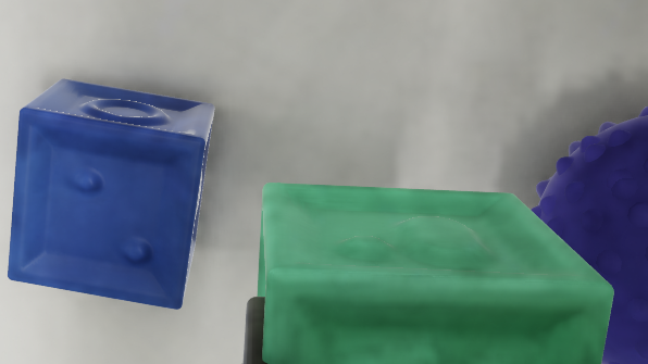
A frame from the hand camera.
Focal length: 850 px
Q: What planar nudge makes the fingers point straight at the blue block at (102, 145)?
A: 0.071 m left and 0.022 m up
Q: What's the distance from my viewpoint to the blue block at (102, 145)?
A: approximately 0.244 m
